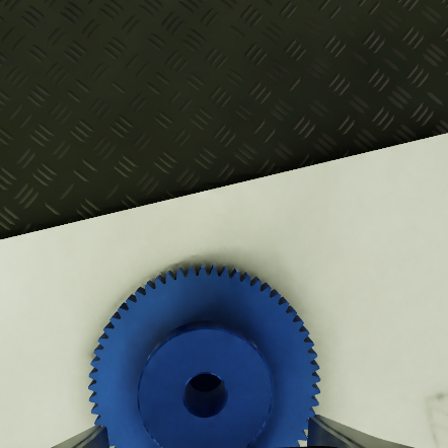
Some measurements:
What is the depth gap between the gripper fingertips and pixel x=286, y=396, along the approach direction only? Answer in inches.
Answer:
Around 0.7 in forward.
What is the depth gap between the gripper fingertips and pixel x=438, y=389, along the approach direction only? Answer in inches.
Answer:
Around 1.0 in forward.
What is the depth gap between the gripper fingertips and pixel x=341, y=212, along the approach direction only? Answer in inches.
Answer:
Around 2.0 in forward.
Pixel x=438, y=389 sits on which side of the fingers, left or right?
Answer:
From what I can see, right.
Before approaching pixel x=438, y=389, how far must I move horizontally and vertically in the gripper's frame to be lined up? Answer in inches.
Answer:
The alignment correction needed for pixel x=438, y=389 in gripper coordinates is 2.6 in to the right and 0.6 in down.
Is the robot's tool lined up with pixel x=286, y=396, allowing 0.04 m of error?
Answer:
Yes
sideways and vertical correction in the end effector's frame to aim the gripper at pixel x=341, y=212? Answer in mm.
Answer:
It's 40 mm to the right and 30 mm up in the gripper's frame.
